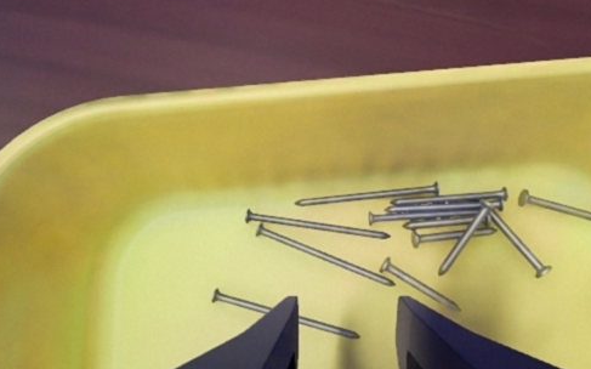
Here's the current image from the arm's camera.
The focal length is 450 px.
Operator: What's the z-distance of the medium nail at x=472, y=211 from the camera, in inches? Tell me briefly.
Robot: About 7 inches from the camera.
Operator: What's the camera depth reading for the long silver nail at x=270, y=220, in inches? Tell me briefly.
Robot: 7 inches, roughly.
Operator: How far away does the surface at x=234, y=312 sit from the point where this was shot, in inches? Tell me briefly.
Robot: 7 inches, roughly.
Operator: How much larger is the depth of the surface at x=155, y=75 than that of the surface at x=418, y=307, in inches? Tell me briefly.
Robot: Around 5 inches deeper.
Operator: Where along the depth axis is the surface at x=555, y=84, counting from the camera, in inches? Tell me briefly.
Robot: The depth is 5 inches.
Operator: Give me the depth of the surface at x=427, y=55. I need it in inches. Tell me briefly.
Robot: Depth: 8 inches.
